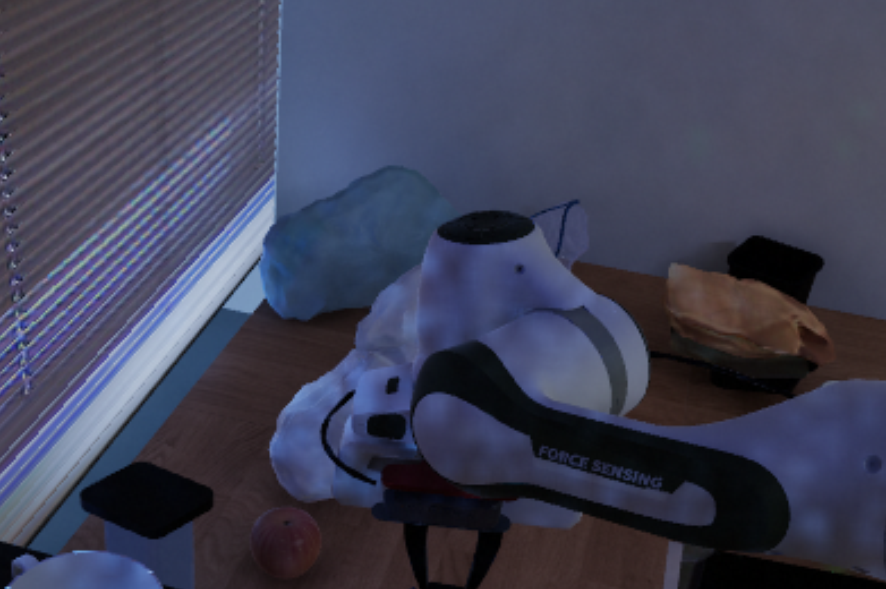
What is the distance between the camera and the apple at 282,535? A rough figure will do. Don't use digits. One hundred twenty-nine centimetres.
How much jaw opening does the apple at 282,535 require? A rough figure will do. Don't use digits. Eight centimetres.
